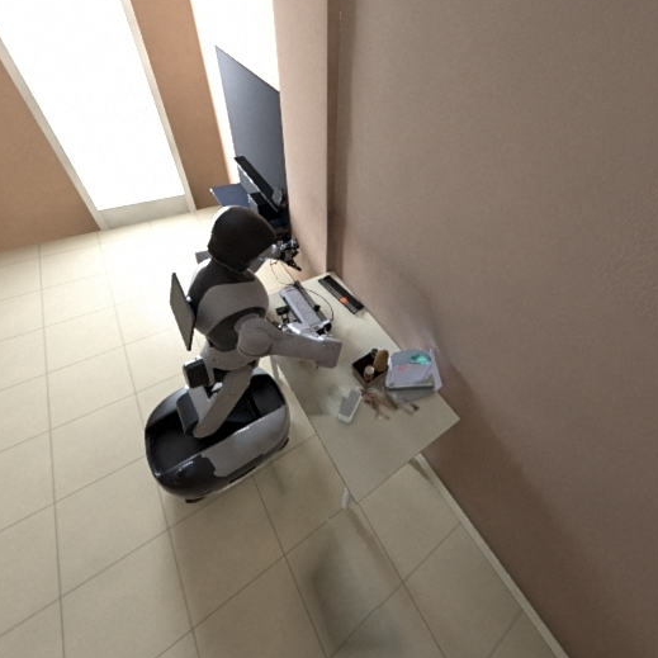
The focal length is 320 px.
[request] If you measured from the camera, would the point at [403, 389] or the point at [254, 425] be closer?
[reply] the point at [403, 389]
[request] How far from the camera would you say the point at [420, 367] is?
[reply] ~4.9 ft
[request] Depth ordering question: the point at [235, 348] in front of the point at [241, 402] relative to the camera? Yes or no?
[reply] yes
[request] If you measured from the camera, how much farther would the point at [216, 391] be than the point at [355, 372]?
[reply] ~1.5 ft
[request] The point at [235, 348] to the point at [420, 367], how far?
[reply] ~2.7 ft
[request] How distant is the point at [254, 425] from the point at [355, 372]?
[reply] ~2.4 ft
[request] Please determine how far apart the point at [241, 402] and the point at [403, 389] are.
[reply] ~3.5 ft
